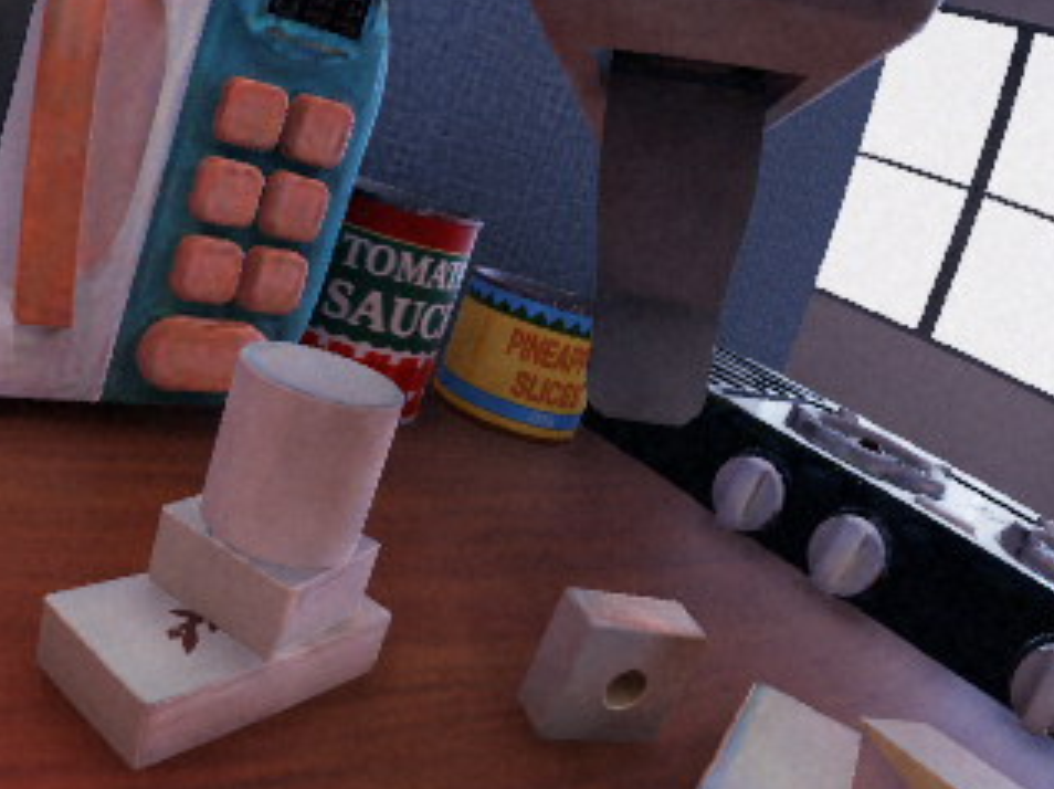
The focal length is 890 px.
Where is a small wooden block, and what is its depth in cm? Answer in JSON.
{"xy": [591, 667], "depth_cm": 16.7}
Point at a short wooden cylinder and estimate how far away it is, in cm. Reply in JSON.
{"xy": [309, 425], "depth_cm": 13.5}
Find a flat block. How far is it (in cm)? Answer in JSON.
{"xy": [154, 648], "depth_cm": 13.5}
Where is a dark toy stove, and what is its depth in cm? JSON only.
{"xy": [823, 472], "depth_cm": 31.8}
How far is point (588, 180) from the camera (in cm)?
44.1
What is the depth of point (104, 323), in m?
0.23
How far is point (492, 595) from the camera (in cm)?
22.5
